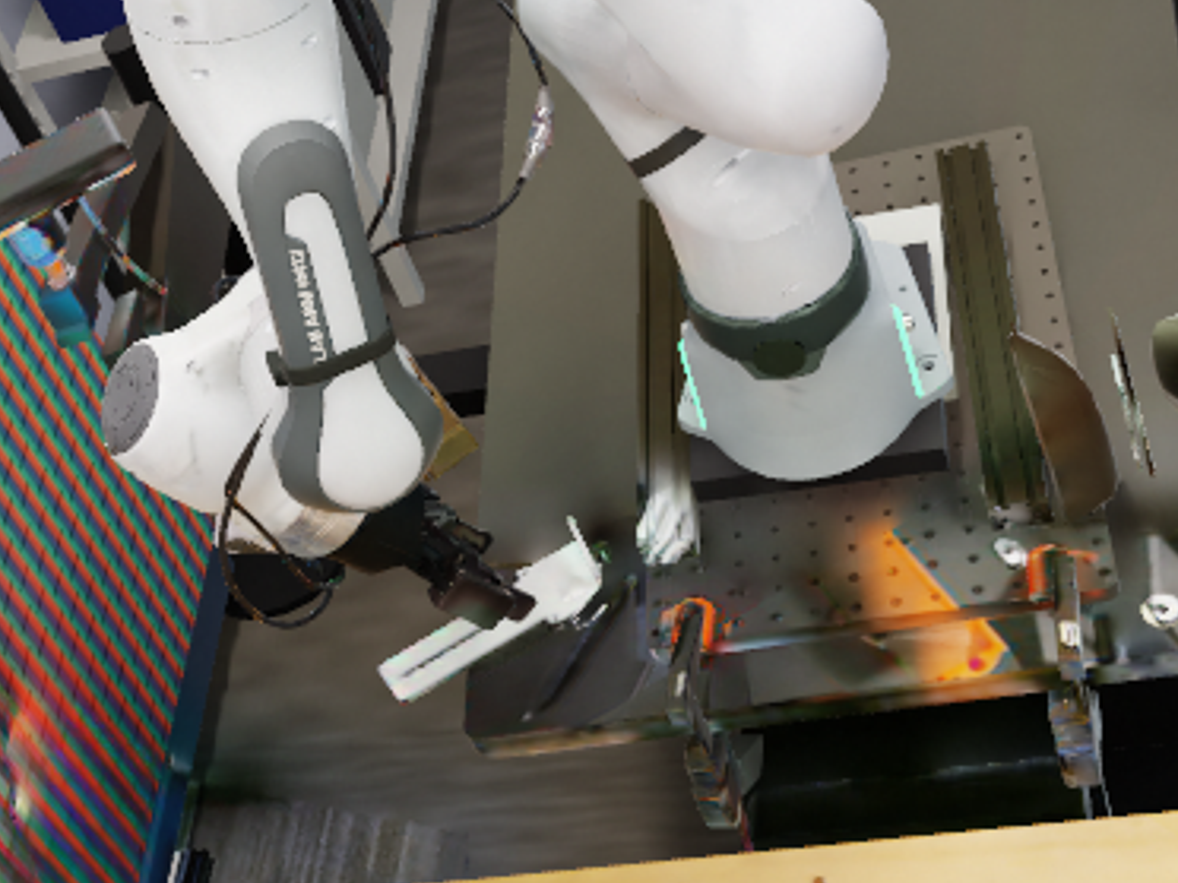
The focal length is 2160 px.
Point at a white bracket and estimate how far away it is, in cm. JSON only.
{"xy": [565, 580], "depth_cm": 153.6}
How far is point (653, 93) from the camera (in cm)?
126.4
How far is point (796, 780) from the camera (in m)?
1.51
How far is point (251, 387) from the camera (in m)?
1.28
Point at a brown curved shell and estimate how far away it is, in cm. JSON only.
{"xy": [1071, 469], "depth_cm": 136.2}
